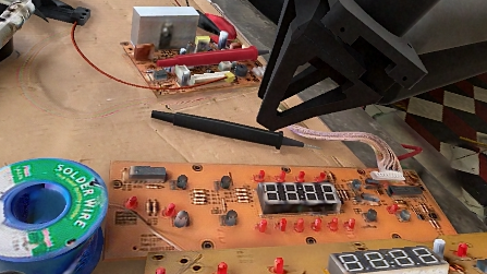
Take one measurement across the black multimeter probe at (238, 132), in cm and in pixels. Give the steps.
Real span ≈ 12.2 cm
Endpoints: (151, 116), (320, 147)
Apparent span = √((320 − 151)² + (147 − 116)²) = 172 px
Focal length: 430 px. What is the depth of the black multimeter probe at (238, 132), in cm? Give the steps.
Depth = focal length × real span ÷ apparent span = 430 × 12.2 ÷ 172 = 30.5 cm
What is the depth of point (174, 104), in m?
0.316
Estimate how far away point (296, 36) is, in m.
0.226
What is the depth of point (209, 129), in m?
0.296
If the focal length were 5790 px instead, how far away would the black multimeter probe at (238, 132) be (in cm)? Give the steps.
Depth = focal length × real span ÷ apparent span = 5790 × 12.2 ÷ 172 = 410.7 cm
